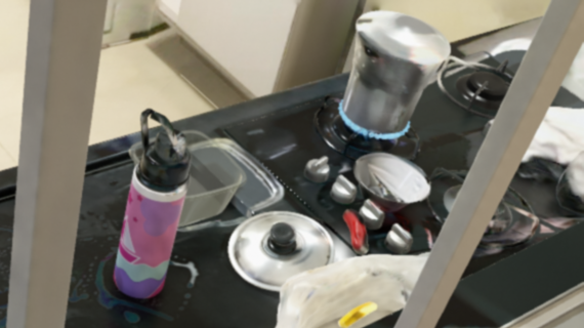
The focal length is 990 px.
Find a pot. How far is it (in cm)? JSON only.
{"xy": [373, 101], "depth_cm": 161.0}
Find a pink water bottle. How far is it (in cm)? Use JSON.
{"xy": [149, 210], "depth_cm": 125.4}
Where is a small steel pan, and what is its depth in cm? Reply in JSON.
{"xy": [390, 189], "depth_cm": 160.6}
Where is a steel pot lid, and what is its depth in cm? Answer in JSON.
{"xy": [281, 248], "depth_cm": 143.5}
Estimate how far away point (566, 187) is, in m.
1.659
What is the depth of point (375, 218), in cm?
151.9
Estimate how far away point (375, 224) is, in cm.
152.4
